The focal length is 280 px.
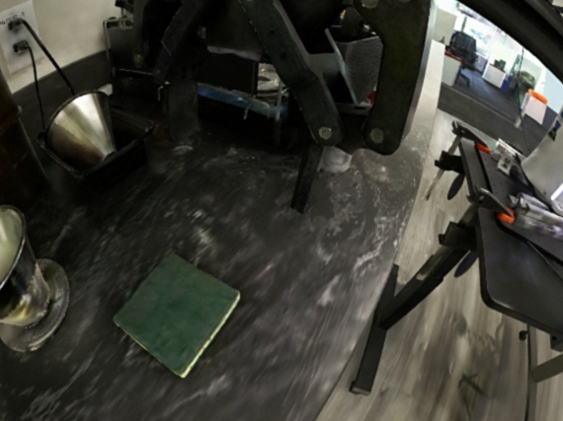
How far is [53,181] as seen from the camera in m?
0.292

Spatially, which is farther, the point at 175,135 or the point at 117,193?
the point at 117,193

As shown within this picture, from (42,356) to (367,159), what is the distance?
1.459 feet

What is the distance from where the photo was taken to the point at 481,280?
317 mm

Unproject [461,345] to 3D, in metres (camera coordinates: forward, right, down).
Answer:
(1.041, 0.886, 0.627)

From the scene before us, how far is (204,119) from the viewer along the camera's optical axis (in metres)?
0.411

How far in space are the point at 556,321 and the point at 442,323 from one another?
999mm

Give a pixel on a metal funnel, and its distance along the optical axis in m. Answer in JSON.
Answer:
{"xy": [86, 121], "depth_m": 0.272}

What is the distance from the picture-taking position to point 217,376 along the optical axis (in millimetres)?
174

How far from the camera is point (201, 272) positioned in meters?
0.214

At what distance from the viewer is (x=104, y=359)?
164 mm

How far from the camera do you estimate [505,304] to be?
280mm

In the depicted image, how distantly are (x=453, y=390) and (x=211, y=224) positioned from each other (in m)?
1.300

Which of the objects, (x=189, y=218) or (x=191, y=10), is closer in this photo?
(x=191, y=10)

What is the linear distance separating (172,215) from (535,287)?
535 millimetres

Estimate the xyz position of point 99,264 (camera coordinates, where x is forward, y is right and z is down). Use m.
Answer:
(0.222, -0.173, 0.050)

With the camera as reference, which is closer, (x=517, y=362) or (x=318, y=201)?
(x=318, y=201)

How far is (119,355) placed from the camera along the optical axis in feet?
0.557
